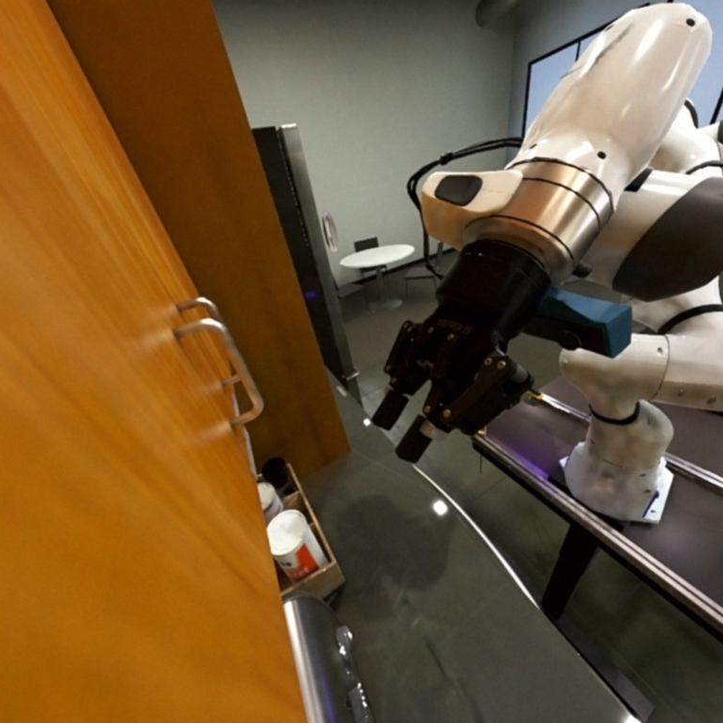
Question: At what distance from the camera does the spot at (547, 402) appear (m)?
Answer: 0.865

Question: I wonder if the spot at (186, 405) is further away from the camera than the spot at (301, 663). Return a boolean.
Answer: False

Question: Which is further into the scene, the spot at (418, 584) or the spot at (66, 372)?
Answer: spot at (418, 584)

